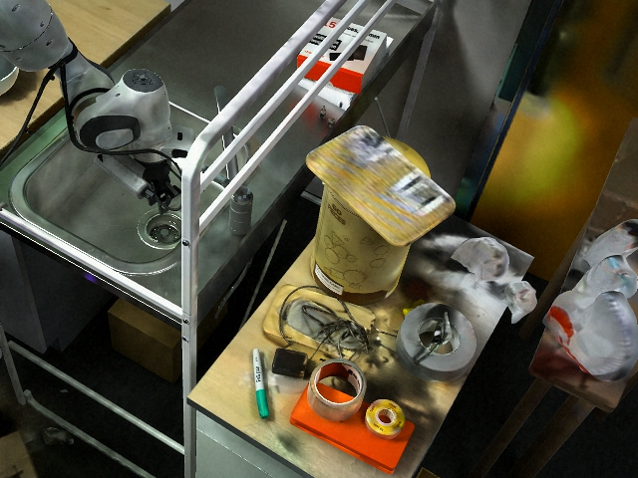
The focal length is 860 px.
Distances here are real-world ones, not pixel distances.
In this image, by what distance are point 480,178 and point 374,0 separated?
0.652 metres

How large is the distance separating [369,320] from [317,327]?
0.101 m

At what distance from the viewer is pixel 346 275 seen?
5.170 feet

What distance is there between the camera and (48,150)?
5.872ft

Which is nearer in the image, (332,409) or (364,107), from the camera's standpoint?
(332,409)

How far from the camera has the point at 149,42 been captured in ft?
6.661

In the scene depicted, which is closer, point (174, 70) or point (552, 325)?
point (552, 325)

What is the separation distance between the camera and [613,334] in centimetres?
162.9

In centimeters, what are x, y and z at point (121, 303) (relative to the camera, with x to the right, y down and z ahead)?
(-55.2, 17.9, 240.6)

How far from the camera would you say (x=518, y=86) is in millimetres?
2264

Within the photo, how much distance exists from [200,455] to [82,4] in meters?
1.109

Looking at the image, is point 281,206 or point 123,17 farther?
point 123,17

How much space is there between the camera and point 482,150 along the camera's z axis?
2475 millimetres

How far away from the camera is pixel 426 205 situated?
1.434 m

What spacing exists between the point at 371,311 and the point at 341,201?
0.925 ft

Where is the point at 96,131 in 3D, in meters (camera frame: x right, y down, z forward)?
(-0.401, -0.193, 1.554)

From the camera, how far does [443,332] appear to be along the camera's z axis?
63.87 inches
